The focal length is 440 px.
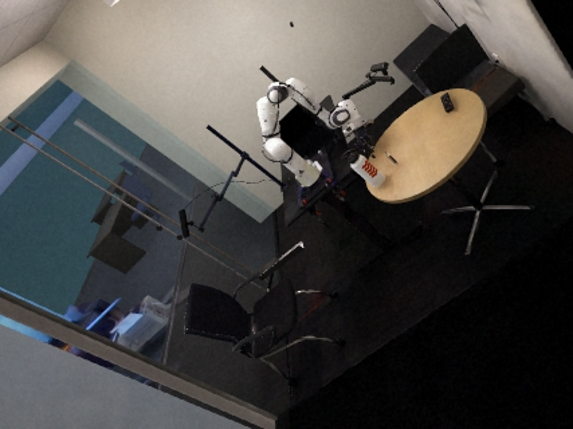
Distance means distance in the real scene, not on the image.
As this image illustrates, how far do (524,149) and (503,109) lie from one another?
1.608 ft

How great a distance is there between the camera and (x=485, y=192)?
9.028ft

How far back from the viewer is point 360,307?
3.072 metres

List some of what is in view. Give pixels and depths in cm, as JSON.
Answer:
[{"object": "white water bottle", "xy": [372, 178], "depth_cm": 244.7}, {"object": "mesh back chair", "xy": [228, 322], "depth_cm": 305.4}]

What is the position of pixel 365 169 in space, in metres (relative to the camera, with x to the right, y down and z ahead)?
(0.437, -0.247, 2.410)

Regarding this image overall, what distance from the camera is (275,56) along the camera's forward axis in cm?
405.0

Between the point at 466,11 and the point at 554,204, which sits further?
the point at 466,11

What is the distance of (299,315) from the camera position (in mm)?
3545

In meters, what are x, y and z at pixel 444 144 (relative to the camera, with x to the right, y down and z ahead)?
(0.822, -0.365, 2.254)

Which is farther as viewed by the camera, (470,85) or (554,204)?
(470,85)

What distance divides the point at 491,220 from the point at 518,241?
0.256 m

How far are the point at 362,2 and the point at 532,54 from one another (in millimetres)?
2121

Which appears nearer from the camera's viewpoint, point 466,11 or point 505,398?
point 505,398

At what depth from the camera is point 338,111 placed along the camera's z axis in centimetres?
258.5

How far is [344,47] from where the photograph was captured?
4041 millimetres

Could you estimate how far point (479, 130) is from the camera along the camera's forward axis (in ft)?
6.919

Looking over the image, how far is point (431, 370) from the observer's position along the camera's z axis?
237.9 centimetres

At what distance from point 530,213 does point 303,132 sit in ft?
5.176
